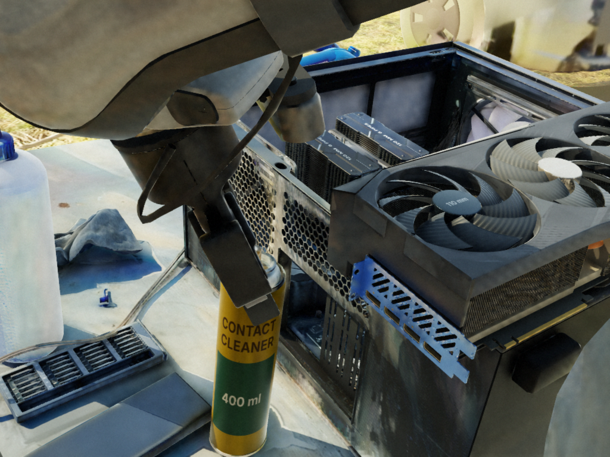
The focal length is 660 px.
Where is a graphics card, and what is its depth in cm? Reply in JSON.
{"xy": [551, 227], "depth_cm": 41.8}
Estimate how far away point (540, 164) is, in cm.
48.8
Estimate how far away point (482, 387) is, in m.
0.452
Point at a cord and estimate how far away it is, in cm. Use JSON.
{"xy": [56, 344], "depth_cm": 64.7}
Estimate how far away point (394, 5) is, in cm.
18.7
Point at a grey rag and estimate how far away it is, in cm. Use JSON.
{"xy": [109, 221], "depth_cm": 83.8}
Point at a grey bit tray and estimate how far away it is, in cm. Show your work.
Position in the image: (56, 384)
Edges: (4, 401), (153, 337)
Span in the image = sqrt((153 - 4)^2 + (401 - 337)^2) = 162 px
Real span ≈ 15.5 cm
Distance from the camera = focal length * real span / span in the image = 660 * 15.5 / 162 = 63.1 cm
